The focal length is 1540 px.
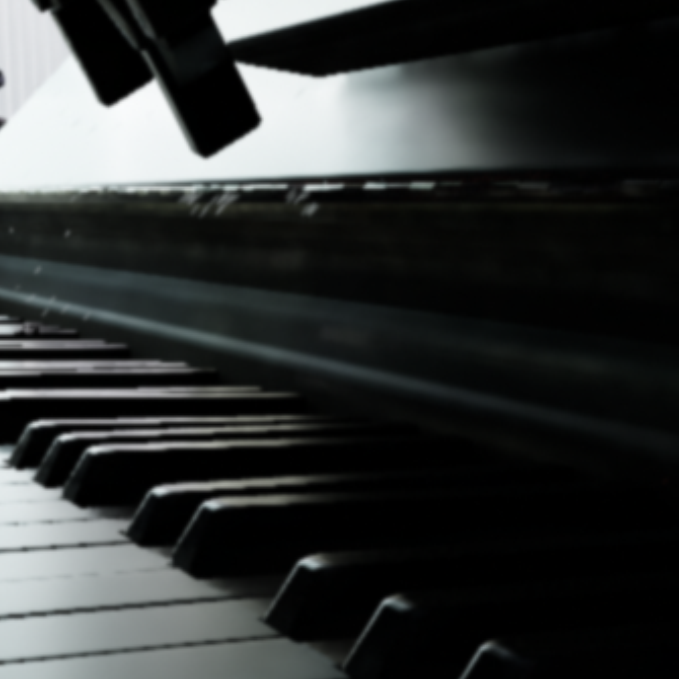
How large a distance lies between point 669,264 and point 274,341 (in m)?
0.193

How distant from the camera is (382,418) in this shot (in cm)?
41.6

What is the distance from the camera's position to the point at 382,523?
284 mm

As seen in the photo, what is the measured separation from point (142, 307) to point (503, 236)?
0.858ft

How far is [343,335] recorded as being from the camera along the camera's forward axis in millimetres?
448

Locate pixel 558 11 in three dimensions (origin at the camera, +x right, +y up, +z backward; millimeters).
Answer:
(49, 73, -352)

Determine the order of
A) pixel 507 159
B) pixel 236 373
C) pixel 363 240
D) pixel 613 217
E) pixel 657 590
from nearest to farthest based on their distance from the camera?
pixel 657 590 → pixel 613 217 → pixel 507 159 → pixel 363 240 → pixel 236 373

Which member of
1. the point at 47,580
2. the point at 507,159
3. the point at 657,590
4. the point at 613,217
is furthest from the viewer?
the point at 507,159

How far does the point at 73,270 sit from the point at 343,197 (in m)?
0.299

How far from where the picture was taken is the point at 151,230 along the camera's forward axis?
1.973 feet

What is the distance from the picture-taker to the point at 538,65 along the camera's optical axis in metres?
0.390

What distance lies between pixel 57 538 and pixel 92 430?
0.299 ft

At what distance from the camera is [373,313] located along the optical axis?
43.8cm

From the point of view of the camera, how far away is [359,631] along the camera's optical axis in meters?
0.235

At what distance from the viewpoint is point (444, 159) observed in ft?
1.271

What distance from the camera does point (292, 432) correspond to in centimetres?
38.2

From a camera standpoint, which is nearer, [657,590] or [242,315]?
[657,590]

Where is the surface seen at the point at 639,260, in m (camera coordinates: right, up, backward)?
(0.062, 0.016, -0.327)

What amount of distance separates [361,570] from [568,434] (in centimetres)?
11.4

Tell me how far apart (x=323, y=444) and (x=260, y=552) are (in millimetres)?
86

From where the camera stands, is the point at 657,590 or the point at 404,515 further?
the point at 404,515

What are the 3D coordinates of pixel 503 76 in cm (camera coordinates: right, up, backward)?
(4.2, 6.7, -40.1)

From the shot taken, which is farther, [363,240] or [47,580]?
[363,240]
